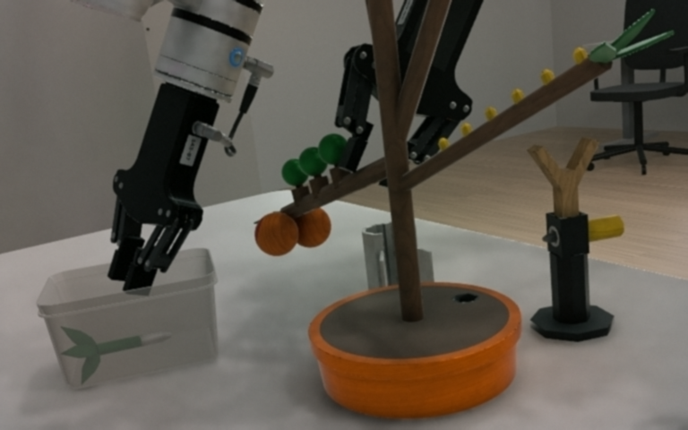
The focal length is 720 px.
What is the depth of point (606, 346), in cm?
46.4
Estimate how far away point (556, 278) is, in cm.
48.6
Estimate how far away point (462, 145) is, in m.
0.38
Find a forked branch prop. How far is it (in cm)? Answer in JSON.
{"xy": [565, 193], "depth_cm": 47.2}
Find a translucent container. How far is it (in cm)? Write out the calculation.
Pixel: (111, 348)
Edges: (49, 334), (214, 299)
Span in pixels = √((214 − 49)² + (334 − 299)²) = 169 px
Physical span ≈ 11.0 cm
Distance = focal length × physical span / span in pixels = 720 × 11.0 / 169 = 46.9 cm
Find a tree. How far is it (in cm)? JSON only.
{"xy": [465, 351], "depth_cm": 39.7}
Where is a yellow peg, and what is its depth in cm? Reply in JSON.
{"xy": [600, 233], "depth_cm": 48.3}
